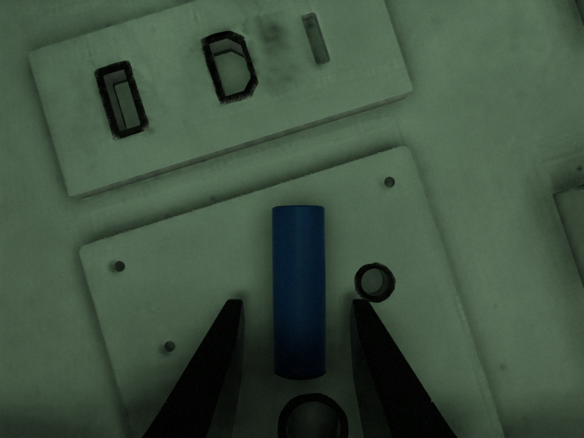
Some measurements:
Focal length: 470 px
**Say the depth of the blue peg @ column 289, row 293. Answer in a sentence.**
In this image, the depth of the blue peg @ column 289, row 293 is roughly 13.4 cm.

**Say the depth of the point at column 570, row 126. Answer in a sentence.**
In this image, the depth of the point at column 570, row 126 is roughly 16.0 cm.

**Say the depth of the point at column 182, row 279. Answer in a sentence.**
In this image, the depth of the point at column 182, row 279 is roughly 14.9 cm.

**Say the depth of the point at column 1, row 253. Answer in a sentence.**
In this image, the depth of the point at column 1, row 253 is roughly 15.8 cm.

